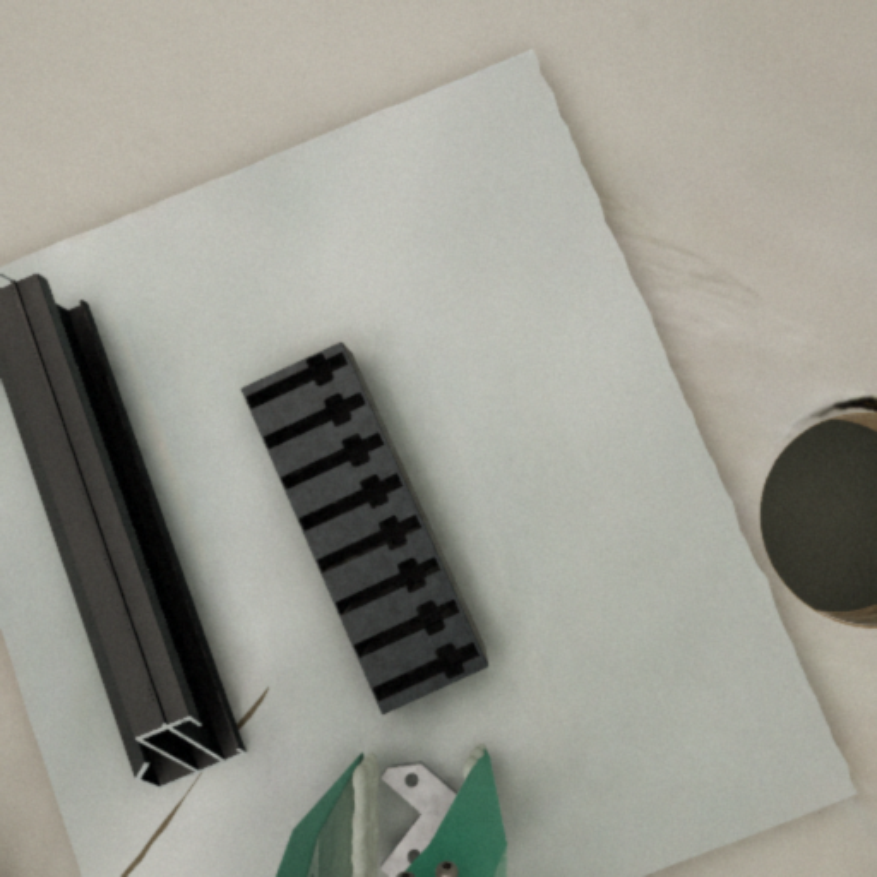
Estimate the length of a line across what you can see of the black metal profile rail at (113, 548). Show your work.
True size ≈ 17.6 cm
Opposite edges: (19, 279), (194, 775)
Apparent size = sqrt((194 - 19)^2 + (775 - 279)^2) = 526 px
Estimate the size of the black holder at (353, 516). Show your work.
True size ≈ 11.7 cm
Opposite edges: (293, 364), (437, 690)
Apparent size = sqrt((437 - 293)^2 + (690 - 364)^2) = 356 px
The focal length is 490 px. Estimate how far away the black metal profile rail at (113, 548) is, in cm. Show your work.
Distance from the camera = focal length * true size / apparent size = 490 * 17.6 / 526 = 16.4 cm
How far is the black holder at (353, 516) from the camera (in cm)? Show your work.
Distance from the camera = focal length * true size / apparent size = 490 * 11.7 / 356 = 16.1 cm
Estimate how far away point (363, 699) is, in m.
0.173
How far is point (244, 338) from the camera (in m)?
0.182
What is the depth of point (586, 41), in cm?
19.9
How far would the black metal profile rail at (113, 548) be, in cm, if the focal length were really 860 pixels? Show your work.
Distance from the camera = focal length * true size / apparent size = 860 * 17.6 / 526 = 28.8 cm
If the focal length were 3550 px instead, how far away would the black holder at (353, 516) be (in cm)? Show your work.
Distance from the camera = focal length * true size / apparent size = 3550 * 11.7 / 356 = 116.7 cm
